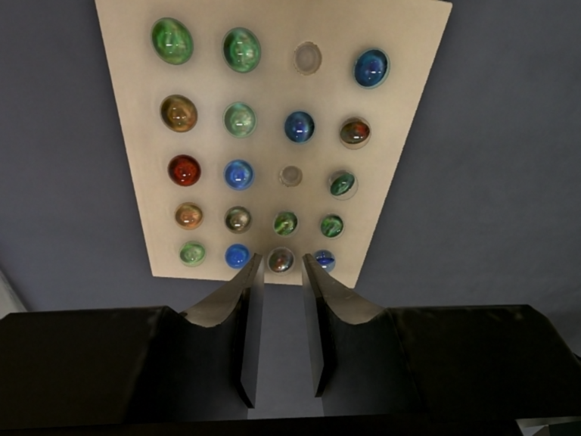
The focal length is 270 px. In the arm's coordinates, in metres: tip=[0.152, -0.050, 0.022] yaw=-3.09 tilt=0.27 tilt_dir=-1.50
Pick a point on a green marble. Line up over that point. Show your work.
Green marble: at (348, 185)
Spot straight below the gripper: (281, 241)
Error right in the image: about 0.031 m
Error up in the image: about 0.039 m
Image right, in the arm's axes = (cos(yaw), sin(yaw)) = (cos(-3.09), sin(-3.09)) = (-0.999, -0.052)
Image up, in the arm's axes = (-sin(yaw), cos(yaw)) = (0.052, -0.999)
Move = error right * image right + error up * image up = 0.031 * (-0.999, -0.052) + 0.039 * (0.052, -0.999) = (-0.029, -0.041) m
Goal = tip + move = (0.152, -0.050) + (-0.029, -0.041) = (0.123, -0.091) m
Length of the move = sqrt((-0.029)^2 + (-0.041)^2) = 0.050 m
Lined up before the move (within 0.02 m)? 0.050 >= 0.02, so no
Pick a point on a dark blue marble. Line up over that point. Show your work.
Dark blue marble: at (296, 134)
Spot straight below the gripper: (281, 241)
Error right in the image: about 0.006 m
Error up in the image: about 0.062 m
Image right, in the arm's axes = (cos(yaw), sin(yaw)) = (cos(-3.09), sin(-3.09)) = (-0.999, -0.052)
Image up, in the arm's axes = (-sin(yaw), cos(yaw)) = (0.052, -0.999)
Move = error right * image right + error up * image up = 0.006 * (-0.999, -0.052) + 0.062 * (0.052, -0.999) = (-0.003, -0.062) m
Goal = tip + move = (0.152, -0.050) + (-0.003, -0.062) = (0.149, -0.112) m
Length of the move = sqrt((-0.003)^2 + (-0.062)^2) = 0.062 m
Lined up before the move (within 0.02 m)? 0.062 >= 0.02, so no
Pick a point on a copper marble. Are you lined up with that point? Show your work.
Copper marble: at (186, 217)
Spot straight below the gripper: (281, 241)
Error right in the image: about -0.045 m
Error up in the image: about 0.022 m
Image right, in the arm's axes = (cos(yaw), sin(yaw)) = (cos(-3.09), sin(-3.09)) = (-0.999, -0.052)
Image up, in the arm's axes = (-sin(yaw), cos(yaw)) = (0.052, -0.999)
Move = error right * image right + error up * image up = -0.045 * (-0.999, -0.052) + 0.022 * (0.052, -0.999) = (0.046, -0.020) m
Goal = tip + move = (0.152, -0.050) + (0.046, -0.020) = (0.198, -0.070) m
Length of the move = sqrt(0.046^2 + (-0.020)^2) = 0.050 m
Lined up (within 0.02 m)? 0.050 >= 0.02, so no
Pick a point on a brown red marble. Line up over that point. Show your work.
Brown red marble: at (358, 132)
Spot straight below the gripper: (281, 241)
Error right in the image: about 0.032 m
Error up in the image: about 0.062 m
Image right, in the arm's axes = (cos(yaw), sin(yaw)) = (cos(-3.09), sin(-3.09)) = (-0.999, -0.052)
Image up, in the arm's axes = (-sin(yaw), cos(yaw)) = (0.052, -0.999)
Move = error right * image right + error up * image up = 0.032 * (-0.999, -0.052) + 0.062 * (0.052, -0.999) = (-0.029, -0.064) m
Goal = tip + move = (0.152, -0.050) + (-0.029, -0.064) = (0.123, -0.114) m
Length of the move = sqrt((-0.029)^2 + (-0.064)^2) = 0.070 m
Lined up before the move (within 0.02 m)? 0.070 >= 0.02, so no
